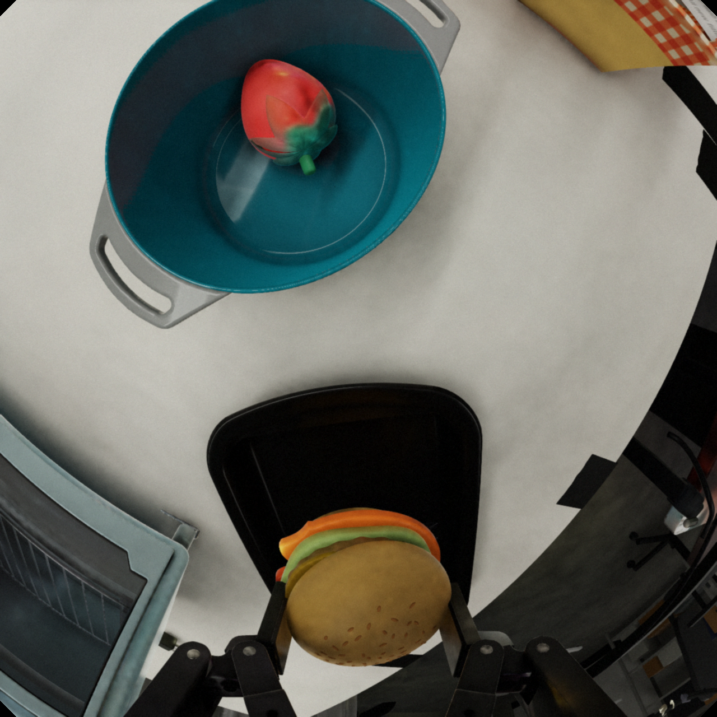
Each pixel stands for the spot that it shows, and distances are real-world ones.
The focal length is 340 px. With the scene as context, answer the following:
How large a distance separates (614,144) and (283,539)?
0.287 meters

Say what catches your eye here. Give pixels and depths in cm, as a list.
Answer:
- toy burger (353,558): 10.5 cm
- toy strawberry (301,120): 11.2 cm

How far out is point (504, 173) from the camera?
0.504 ft

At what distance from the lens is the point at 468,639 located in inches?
3.32

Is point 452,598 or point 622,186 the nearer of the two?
point 452,598

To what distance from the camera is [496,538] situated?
23.4cm

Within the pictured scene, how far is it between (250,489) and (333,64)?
23.9 cm

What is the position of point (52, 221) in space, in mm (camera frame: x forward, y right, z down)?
(153, -209, -94)

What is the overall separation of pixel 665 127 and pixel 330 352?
292 millimetres

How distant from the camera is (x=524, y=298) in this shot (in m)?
0.175

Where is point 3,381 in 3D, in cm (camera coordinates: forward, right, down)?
(19.0, -32.3, 2.1)

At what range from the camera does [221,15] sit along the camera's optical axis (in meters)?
0.071

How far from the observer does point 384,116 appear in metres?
0.139

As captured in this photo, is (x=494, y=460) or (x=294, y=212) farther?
(x=494, y=460)

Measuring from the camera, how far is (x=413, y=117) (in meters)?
0.108

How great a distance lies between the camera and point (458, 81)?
13.7 centimetres

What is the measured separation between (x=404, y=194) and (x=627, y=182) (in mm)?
166

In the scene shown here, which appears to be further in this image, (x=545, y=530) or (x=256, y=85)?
(x=545, y=530)
